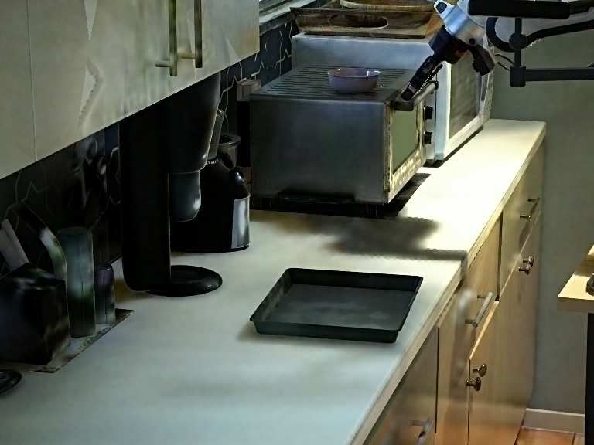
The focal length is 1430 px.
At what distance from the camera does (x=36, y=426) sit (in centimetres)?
200.9

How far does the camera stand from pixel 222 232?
2810 mm

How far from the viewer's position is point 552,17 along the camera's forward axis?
245.6cm

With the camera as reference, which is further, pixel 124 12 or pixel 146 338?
pixel 146 338

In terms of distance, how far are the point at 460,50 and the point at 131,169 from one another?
0.834 metres

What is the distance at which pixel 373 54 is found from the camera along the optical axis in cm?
348.1

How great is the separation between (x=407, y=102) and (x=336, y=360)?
90.4cm

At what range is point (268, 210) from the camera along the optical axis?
3.119 meters

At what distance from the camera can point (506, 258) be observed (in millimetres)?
3401

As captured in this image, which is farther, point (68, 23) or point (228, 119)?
point (228, 119)

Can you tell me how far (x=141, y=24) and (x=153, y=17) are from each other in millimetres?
46

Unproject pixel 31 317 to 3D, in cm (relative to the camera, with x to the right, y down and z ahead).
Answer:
(-40.9, 14.6, 221.0)

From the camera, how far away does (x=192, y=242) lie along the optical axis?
2.814 m

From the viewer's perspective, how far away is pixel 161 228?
99.63 inches

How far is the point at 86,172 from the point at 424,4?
145.6cm

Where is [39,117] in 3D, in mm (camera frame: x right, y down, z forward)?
(-298, -121, 1660)

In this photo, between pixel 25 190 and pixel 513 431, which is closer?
pixel 25 190
